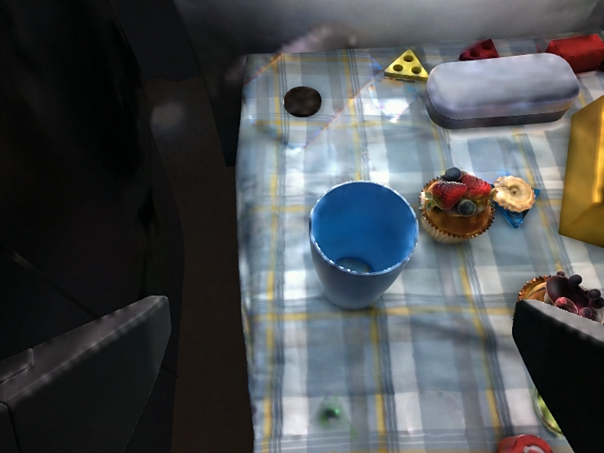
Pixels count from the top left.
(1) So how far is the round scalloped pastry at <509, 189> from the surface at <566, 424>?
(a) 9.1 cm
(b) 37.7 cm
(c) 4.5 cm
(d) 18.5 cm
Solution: b
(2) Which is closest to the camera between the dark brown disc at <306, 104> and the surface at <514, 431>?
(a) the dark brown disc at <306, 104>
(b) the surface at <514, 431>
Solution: b
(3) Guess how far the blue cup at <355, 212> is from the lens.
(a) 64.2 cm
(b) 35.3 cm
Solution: b
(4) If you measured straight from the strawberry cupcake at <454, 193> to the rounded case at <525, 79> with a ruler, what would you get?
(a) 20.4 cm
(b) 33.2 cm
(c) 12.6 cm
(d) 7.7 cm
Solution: a
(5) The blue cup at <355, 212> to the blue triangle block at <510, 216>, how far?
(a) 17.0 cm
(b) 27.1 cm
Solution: a
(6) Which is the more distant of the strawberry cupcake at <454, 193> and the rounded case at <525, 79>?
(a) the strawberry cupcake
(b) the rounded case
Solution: b
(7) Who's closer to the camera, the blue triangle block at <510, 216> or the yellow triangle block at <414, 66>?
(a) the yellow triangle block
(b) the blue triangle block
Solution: b
